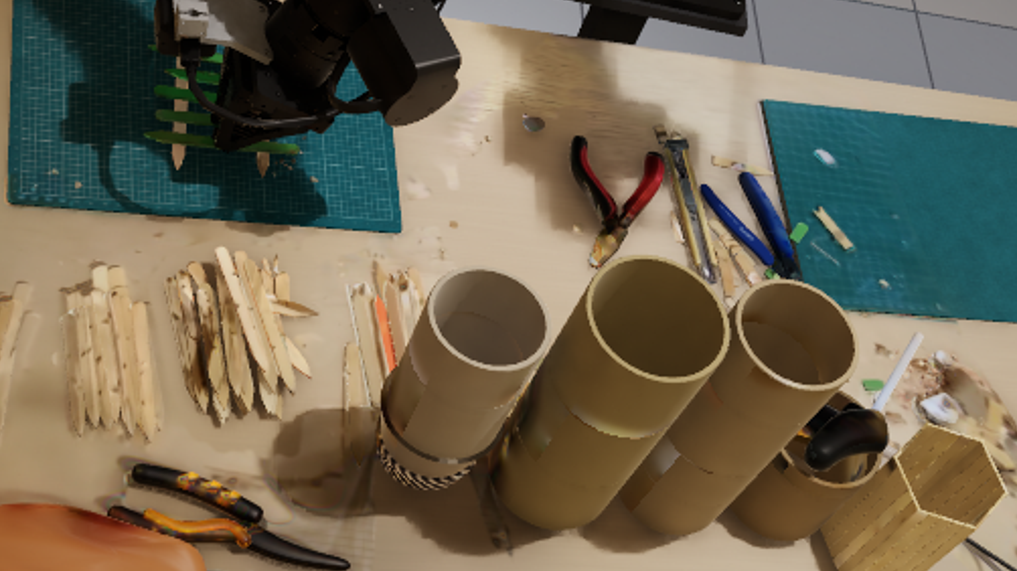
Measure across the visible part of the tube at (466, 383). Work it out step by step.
Actual size: about 7.8 cm
Opposite edges: (404, 352), (512, 407)
Size in the image = sqrt((512 - 404)^2 + (407 - 352)^2) = 121 px
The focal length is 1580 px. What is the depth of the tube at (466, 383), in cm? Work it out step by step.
Depth = focal length * actual size / size in the image = 1580 * 7.8 / 121 = 101.9 cm
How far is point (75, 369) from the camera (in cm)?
110.3
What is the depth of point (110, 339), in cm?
112.1
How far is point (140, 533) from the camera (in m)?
1.034
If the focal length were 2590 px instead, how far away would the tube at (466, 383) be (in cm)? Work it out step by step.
Depth = focal length * actual size / size in the image = 2590 * 7.8 / 121 = 167.0 cm
